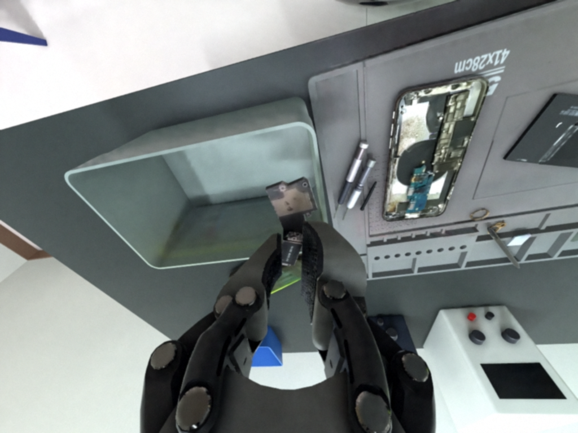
[request] How much more forward travel do the fingers need to be level with the disassembled smartphone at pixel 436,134, in inches?
[reply] 4.3 inches
[request] Tell me whether the jaws would still fall short of the precision screwdriver at pixel 355,194 once pushed 3 inches along their axis.
[reply] Yes
[request] How far is the bench power supply at pixel 486,353 from where the picture was taken, in inches?
[reply] 13.2 inches
[request] How far sideways must you move the gripper to be aligned with the disassembled smartphone, in inches?
[reply] Right 5.1 inches
[request] Verify: TCP axis passes within 2 inches of the precision screwdriver at pixel 355,194.
[reply] No
[request] Where does the bench power supply at pixel 486,353 sit, left or right, with respect to the gripper?
[reply] Right
